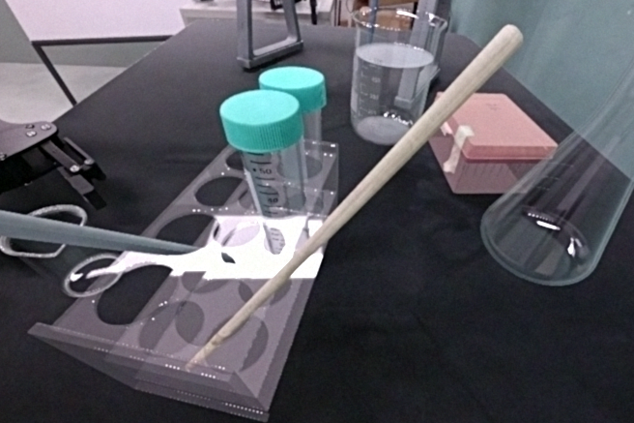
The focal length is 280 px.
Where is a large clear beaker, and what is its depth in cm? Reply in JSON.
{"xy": [389, 58], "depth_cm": 26.3}
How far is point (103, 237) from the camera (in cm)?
9.7
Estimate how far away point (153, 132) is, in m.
0.33
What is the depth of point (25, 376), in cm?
15.2
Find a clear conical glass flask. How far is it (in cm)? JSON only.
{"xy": [576, 190], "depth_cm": 16.7}
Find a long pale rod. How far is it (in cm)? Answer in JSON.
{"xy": [510, 37], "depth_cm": 5.2}
